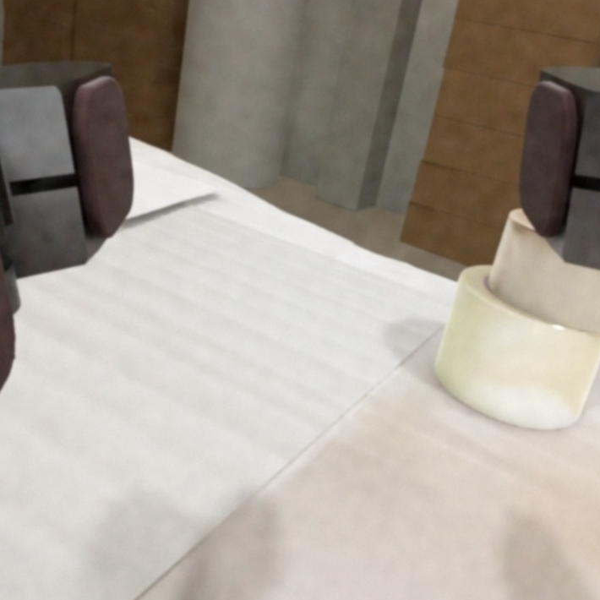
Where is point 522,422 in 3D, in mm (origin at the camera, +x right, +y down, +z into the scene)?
(141, 77, 383)

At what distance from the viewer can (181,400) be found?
348 millimetres

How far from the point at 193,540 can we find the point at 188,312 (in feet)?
0.696

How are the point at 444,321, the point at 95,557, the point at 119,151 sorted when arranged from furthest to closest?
the point at 444,321, the point at 95,557, the point at 119,151

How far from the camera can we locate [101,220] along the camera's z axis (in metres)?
0.120

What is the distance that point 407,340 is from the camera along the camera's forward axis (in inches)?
18.49

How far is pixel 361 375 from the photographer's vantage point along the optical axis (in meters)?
0.407

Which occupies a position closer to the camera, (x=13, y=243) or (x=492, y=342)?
(x=13, y=243)

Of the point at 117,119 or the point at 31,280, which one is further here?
the point at 31,280

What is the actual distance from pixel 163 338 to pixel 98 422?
97 millimetres

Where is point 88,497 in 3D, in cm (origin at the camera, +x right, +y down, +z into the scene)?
(-8.9, 8.3, 27.4)

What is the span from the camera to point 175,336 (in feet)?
1.357

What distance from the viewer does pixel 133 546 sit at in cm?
25.4

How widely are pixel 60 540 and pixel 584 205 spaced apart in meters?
0.230

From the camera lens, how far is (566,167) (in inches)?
4.35

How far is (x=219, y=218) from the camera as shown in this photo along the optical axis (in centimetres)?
67.0

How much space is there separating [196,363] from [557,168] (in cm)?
30.4
